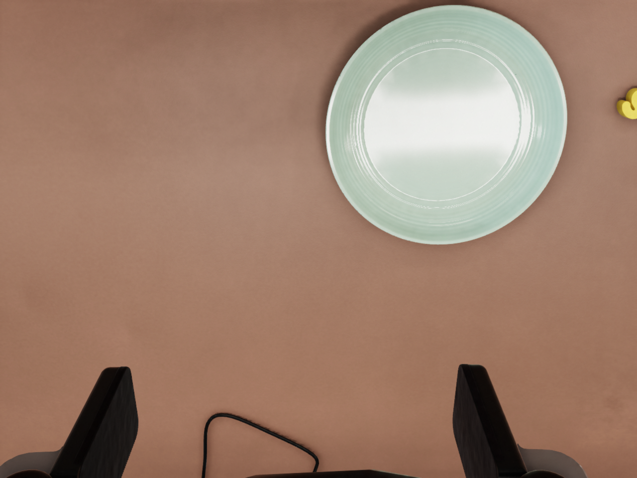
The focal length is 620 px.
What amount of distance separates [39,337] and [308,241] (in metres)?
0.298

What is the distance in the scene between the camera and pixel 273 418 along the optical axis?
65.4 centimetres

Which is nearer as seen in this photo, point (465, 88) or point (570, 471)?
point (570, 471)

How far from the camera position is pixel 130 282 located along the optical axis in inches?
23.83

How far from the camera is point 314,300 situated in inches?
23.78

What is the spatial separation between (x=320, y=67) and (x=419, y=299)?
0.781ft

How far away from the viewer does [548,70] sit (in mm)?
497

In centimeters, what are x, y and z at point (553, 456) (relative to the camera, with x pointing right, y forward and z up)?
(4.9, 12.9, -4.5)

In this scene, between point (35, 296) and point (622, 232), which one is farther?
point (35, 296)

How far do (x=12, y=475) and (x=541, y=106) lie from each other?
498 millimetres

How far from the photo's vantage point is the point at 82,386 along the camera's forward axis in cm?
65.0

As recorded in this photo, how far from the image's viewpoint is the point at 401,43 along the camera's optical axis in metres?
0.511

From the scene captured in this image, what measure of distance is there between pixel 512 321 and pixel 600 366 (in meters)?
0.105

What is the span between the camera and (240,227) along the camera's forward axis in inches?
22.86

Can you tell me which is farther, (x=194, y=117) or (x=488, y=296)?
(x=488, y=296)

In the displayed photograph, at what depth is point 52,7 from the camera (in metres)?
0.520

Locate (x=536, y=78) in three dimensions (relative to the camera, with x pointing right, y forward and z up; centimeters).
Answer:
(18.1, 51.2, 13.3)
